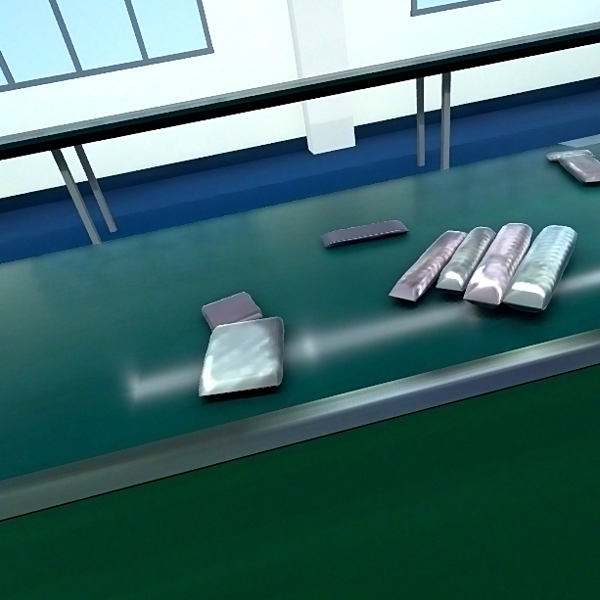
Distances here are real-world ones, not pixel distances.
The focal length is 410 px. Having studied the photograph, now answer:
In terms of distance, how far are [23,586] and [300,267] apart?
240 mm

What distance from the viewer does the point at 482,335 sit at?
0.719 ft

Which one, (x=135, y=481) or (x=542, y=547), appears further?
(x=135, y=481)

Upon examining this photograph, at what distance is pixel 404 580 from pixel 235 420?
3.84 inches

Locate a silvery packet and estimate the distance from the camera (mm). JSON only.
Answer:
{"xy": [230, 358], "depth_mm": 222}

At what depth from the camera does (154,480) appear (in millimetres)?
177

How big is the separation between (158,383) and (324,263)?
0.155 metres

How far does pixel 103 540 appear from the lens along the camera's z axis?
0.158 m

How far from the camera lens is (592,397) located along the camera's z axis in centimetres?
17.7

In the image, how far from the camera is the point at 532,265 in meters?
0.232

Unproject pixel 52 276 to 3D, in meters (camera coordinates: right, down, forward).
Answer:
(-0.238, -0.023, 0.395)

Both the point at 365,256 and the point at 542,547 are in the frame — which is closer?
the point at 542,547

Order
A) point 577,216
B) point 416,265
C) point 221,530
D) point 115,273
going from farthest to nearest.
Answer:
point 115,273 > point 577,216 > point 416,265 > point 221,530

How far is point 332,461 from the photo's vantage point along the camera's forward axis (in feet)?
0.562

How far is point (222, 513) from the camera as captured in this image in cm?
16.0

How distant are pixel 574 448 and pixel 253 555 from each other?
128 millimetres

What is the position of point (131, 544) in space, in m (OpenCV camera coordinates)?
(-0.063, 0.092, 0.155)

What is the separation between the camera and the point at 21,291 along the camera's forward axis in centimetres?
37.7
